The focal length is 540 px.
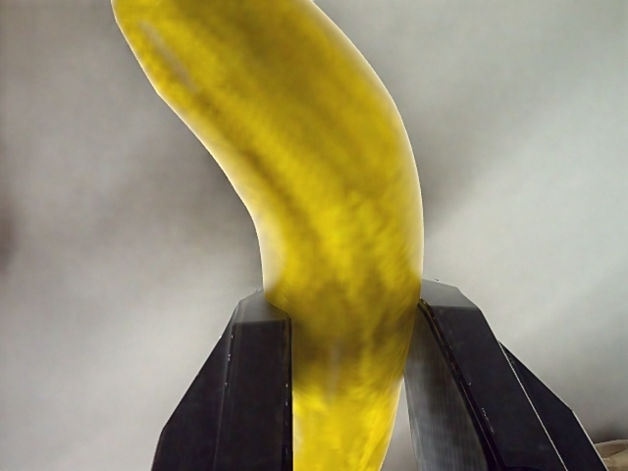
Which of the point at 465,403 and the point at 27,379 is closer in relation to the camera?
the point at 465,403

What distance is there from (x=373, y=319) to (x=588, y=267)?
0.253 ft

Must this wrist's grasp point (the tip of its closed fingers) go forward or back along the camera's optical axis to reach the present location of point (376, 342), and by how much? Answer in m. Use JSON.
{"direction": "back", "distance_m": 0.029}

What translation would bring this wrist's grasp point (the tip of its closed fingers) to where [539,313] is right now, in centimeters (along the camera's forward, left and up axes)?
(2.3, -5.0, -0.8)

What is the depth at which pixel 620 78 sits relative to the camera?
0.329ft

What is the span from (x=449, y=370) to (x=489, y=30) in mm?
59

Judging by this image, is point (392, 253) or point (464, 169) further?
point (464, 169)

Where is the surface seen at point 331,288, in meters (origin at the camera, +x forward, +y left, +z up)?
(0.063, -0.002, -0.006)

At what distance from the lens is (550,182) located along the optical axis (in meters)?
0.108

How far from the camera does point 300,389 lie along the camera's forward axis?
8.9cm

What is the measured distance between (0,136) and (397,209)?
0.203 ft

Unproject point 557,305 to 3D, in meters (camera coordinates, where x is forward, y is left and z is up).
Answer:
(0.127, -0.058, -0.017)

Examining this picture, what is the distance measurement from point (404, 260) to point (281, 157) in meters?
0.025

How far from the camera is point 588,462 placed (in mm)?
58

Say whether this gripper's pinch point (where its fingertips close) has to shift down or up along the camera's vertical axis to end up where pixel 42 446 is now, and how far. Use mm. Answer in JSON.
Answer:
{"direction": "down", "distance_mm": 34}

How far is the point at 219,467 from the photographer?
51 millimetres

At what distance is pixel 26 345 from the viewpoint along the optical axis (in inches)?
3.88

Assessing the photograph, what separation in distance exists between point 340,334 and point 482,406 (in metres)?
0.021

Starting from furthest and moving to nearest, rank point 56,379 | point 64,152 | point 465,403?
point 56,379, point 64,152, point 465,403

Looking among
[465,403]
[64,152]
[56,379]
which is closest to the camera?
[465,403]

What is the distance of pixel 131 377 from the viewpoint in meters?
0.108

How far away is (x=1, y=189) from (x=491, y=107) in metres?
0.084

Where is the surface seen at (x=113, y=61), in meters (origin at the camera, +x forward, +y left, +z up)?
(0.079, 0.029, 0.026)

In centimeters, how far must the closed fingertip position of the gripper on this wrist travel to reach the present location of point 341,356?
2.8

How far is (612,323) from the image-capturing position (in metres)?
0.134

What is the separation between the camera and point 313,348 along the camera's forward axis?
7.7cm

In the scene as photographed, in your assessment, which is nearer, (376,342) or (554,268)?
(376,342)
